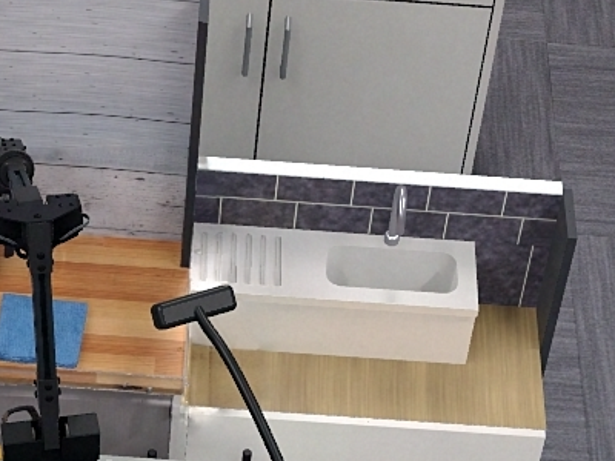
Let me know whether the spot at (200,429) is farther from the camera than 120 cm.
Yep.
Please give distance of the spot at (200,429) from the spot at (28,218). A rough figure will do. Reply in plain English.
They're about 59 cm apart.
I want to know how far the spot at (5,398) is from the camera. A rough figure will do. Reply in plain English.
I'd estimate 281 cm.
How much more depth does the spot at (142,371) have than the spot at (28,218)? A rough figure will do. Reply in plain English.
The spot at (142,371) sits 36 cm further back.
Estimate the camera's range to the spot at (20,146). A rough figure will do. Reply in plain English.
It's 266 cm away.
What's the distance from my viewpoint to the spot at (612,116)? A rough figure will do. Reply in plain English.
Depth: 409 cm.
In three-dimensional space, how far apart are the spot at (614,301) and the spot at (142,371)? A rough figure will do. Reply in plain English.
About 122 cm.
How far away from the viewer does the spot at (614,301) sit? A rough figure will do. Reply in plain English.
Looks like 376 cm.
